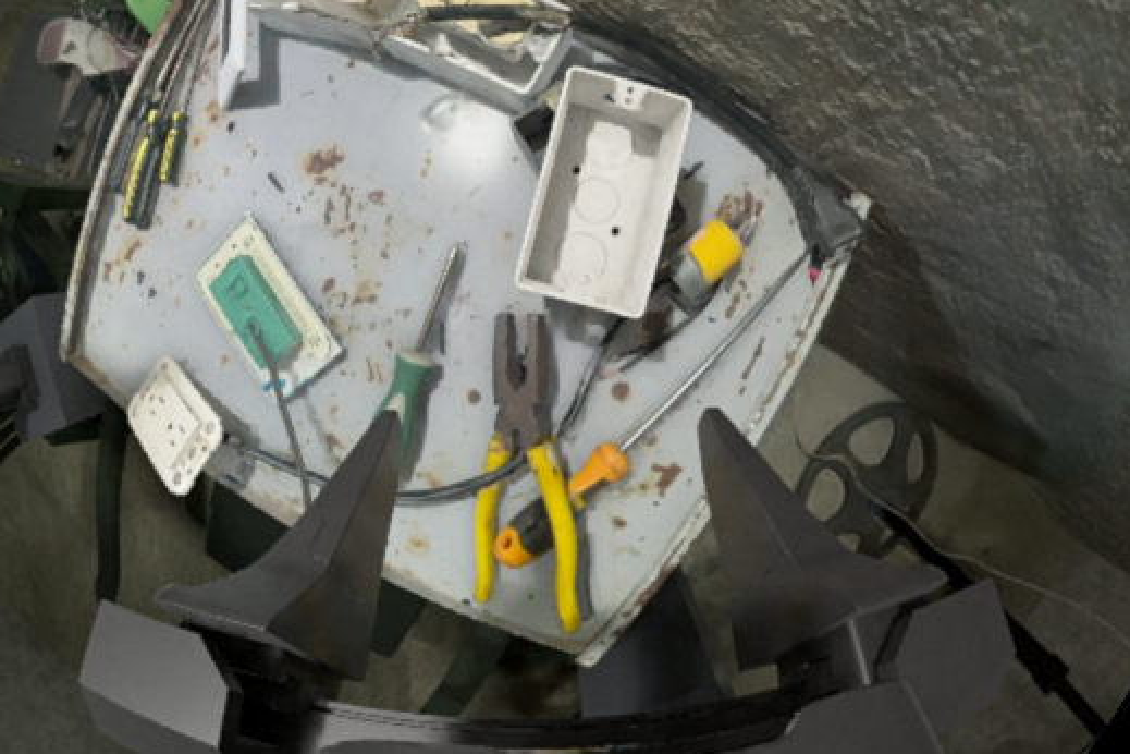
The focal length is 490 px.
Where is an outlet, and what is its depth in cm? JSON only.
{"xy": [279, 330], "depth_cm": 28.9}
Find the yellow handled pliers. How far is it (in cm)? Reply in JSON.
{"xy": [517, 410], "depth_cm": 29.0}
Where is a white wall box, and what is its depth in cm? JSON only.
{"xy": [586, 208], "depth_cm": 25.0}
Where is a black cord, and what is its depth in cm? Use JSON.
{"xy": [830, 216], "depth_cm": 24.2}
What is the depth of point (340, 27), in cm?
24.6
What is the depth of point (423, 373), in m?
0.290
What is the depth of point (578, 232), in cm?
25.2
